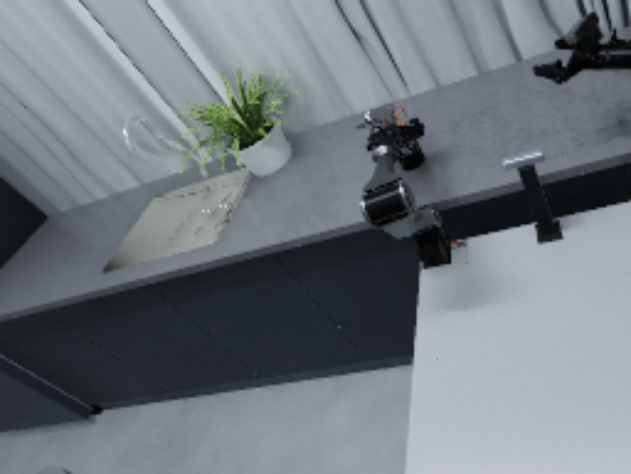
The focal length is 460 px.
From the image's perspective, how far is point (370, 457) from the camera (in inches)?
71.71

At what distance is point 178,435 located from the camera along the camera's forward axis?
7.955ft

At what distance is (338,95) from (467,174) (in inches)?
30.55

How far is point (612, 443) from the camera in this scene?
761mm

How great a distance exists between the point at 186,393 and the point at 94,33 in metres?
1.667

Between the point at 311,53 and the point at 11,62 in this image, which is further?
the point at 11,62

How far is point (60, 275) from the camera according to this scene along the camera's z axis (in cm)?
211.2

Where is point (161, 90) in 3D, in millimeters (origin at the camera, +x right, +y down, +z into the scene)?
(-614, -626, 1954)

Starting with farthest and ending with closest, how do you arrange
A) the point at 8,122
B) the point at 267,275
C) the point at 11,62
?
1. the point at 8,122
2. the point at 11,62
3. the point at 267,275

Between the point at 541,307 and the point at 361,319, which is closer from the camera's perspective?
the point at 541,307

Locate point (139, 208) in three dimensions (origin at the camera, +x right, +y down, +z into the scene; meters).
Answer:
(-0.736, -0.158, 2.192)

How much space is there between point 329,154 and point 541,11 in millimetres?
894

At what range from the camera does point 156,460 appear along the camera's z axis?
2.404m

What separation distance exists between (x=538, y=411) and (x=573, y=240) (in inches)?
15.44

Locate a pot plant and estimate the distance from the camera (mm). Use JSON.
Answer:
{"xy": [255, 137], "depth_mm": 1721}

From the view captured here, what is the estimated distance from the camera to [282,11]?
5.117ft

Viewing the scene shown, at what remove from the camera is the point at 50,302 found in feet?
6.512

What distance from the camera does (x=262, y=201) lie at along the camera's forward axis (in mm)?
1685
